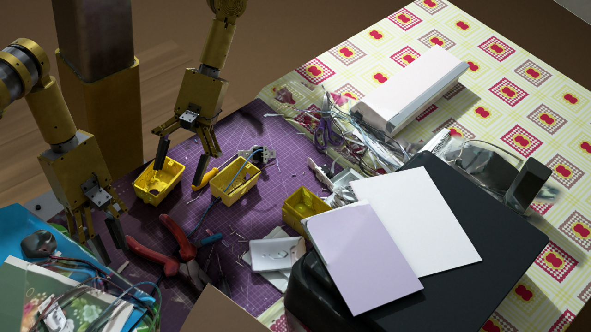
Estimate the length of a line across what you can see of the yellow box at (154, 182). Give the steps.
True size: about 10.9 cm
Edge pixels: (141, 198), (175, 160)
Size in the image = sqrt((175 - 141)^2 + (198 - 160)^2) = 51 px
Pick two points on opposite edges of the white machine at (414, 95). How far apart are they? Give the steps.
True size: about 12.1 cm
Edge pixels: (396, 73), (426, 109)
Size in the image = sqrt((426 - 396)^2 + (109 - 73)^2) = 47 px
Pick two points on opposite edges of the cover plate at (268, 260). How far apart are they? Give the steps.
True size: about 11.7 cm
Edge pixels: (250, 256), (306, 251)
Size in the image = sqrt((306 - 250)^2 + (256 - 251)^2) = 56 px
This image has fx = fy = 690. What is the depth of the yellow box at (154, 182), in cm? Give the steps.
Depth = focal length * true size / size in the image = 690 * 10.9 / 51 = 147.5 cm
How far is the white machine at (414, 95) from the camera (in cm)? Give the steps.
Depth = focal length * true size / size in the image = 690 * 12.1 / 47 = 177.6 cm
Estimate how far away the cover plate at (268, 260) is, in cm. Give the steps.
Depth = focal length * true size / size in the image = 690 * 11.7 / 56 = 144.2 cm
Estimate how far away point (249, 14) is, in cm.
311.5
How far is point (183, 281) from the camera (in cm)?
135.9
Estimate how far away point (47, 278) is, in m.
1.267
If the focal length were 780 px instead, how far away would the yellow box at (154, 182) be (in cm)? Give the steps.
Depth = focal length * true size / size in the image = 780 * 10.9 / 51 = 166.7 cm
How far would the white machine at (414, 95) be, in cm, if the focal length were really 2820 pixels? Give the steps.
Depth = focal length * true size / size in the image = 2820 * 12.1 / 47 = 726.0 cm
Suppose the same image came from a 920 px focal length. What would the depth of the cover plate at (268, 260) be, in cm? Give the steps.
Depth = focal length * true size / size in the image = 920 * 11.7 / 56 = 192.2 cm
